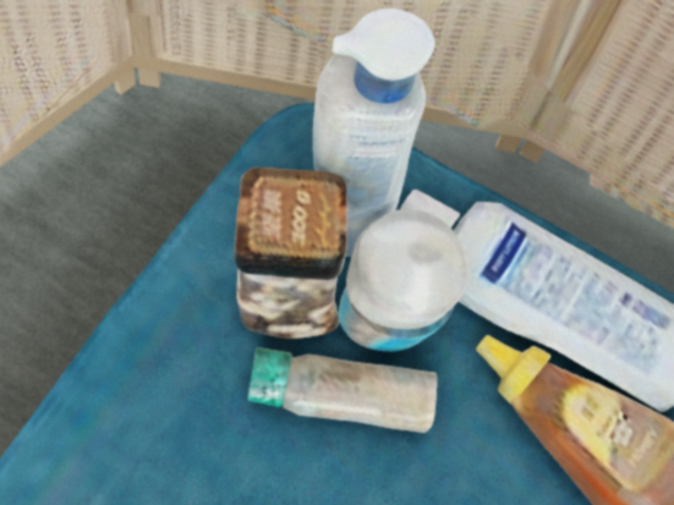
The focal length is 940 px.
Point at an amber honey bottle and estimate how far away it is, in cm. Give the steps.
Pixel: (574, 420)
Edge pixels: (572, 480), (643, 404)
Size in pixels = √((643 - 572)² + (480 - 404)²) = 104 px
Actual size ≈ 6.3 cm
Distance = focal length · actual size / size in pixels = 940 · 6.3 / 104 = 56.9 cm
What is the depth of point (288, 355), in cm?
57.6
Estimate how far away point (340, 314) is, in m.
0.60
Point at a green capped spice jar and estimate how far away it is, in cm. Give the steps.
Pixel: (400, 393)
Edge pixels: (287, 382), (435, 403)
Size in pixels = √((435 - 287)² + (403 - 382)²) = 149 px
Actual size ≈ 9.0 cm
Distance = focal length · actual size / size in pixels = 940 · 9.0 / 149 = 56.8 cm
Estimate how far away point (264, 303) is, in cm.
57.1
